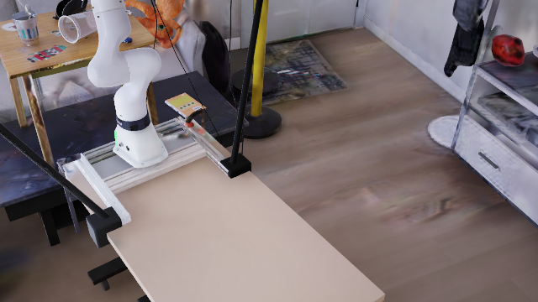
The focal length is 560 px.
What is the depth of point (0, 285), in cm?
250.0
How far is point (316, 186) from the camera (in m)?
3.085
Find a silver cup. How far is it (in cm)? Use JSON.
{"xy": [24, 29], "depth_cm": 226.6}
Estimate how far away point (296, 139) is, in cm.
342.1
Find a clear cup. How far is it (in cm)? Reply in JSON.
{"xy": [71, 31], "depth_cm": 239.2}
